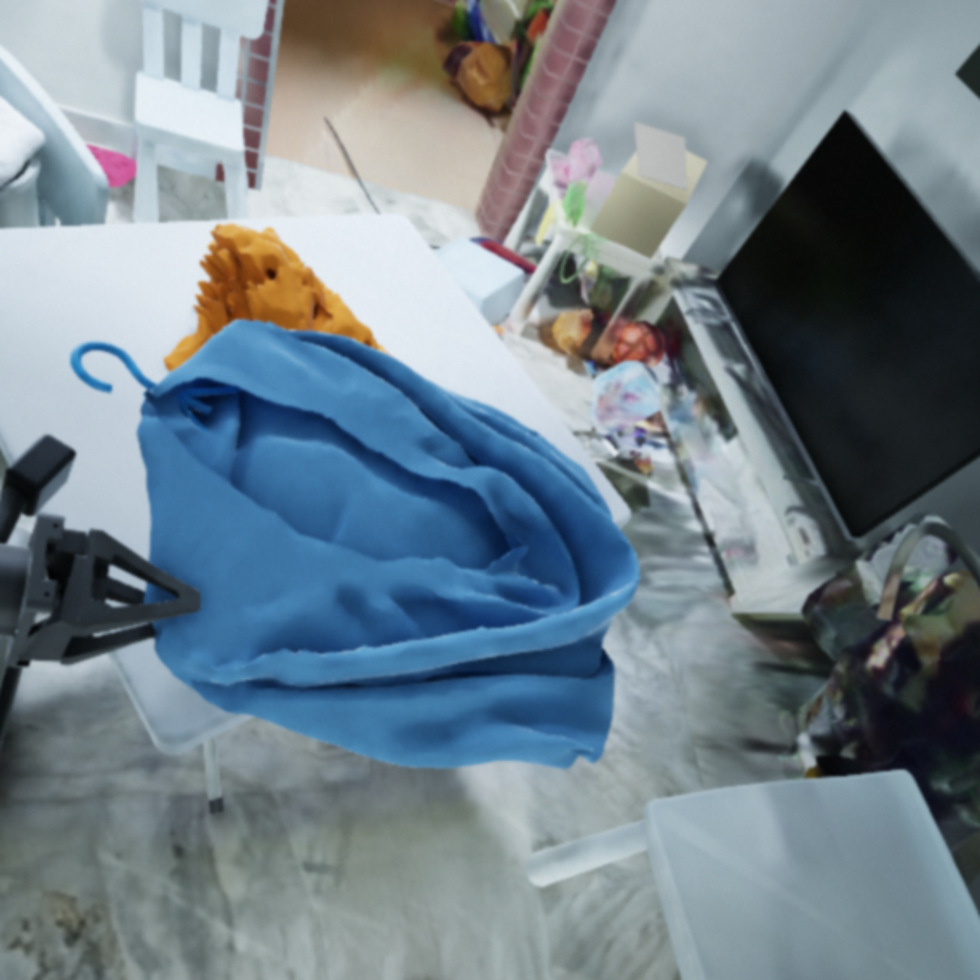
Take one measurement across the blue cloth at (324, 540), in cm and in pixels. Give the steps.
Physical size: about 43.2 cm
Endpoints: (150, 506), (631, 601)
Apparent size = sqrt((631 - 150)^2 + (601 - 506)^2) = 490 px
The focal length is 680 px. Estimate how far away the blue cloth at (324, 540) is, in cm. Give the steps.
Depth = focal length * physical size / apparent size = 680 * 43.2 / 490 = 60.0 cm
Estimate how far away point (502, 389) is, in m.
1.134
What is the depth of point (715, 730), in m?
1.913
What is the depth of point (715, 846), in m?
1.149
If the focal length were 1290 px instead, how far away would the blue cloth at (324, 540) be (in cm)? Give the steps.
Depth = focal length * physical size / apparent size = 1290 * 43.2 / 490 = 113.7 cm
